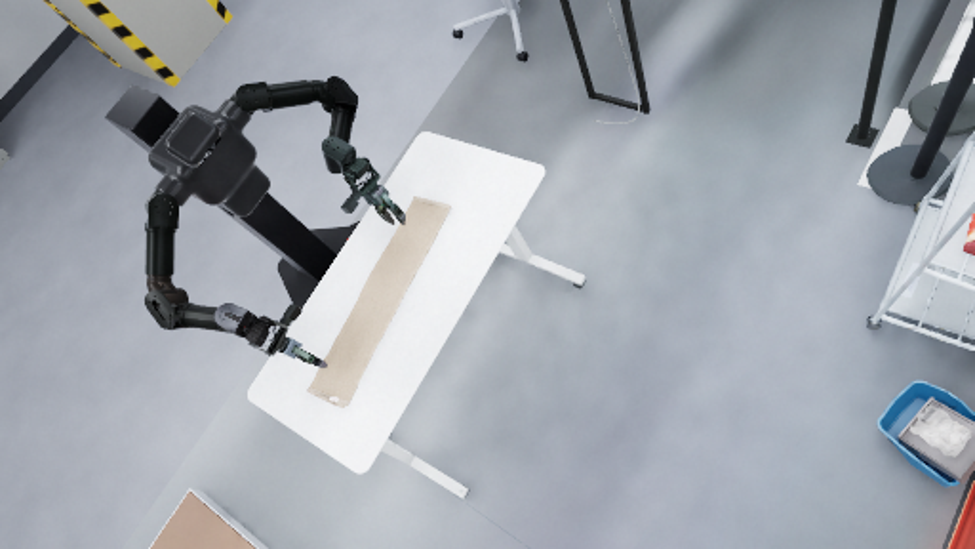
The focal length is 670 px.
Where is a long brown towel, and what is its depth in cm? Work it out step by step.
Location: (368, 323)
Endpoints: (325, 401), (434, 200)
Size in the image = sqrt((434 - 325)^2 + (401 - 200)^2) = 229 px
Actual size: about 79.6 cm
Distance = focal length * actual size / size in the image = 670 * 79.6 / 229 = 232.9 cm
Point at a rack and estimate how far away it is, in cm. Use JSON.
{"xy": [941, 284], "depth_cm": 242.1}
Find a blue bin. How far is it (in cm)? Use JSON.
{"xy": [892, 420], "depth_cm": 233.8}
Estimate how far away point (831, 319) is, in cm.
257.3
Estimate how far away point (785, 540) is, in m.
2.294
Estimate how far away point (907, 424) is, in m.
2.327
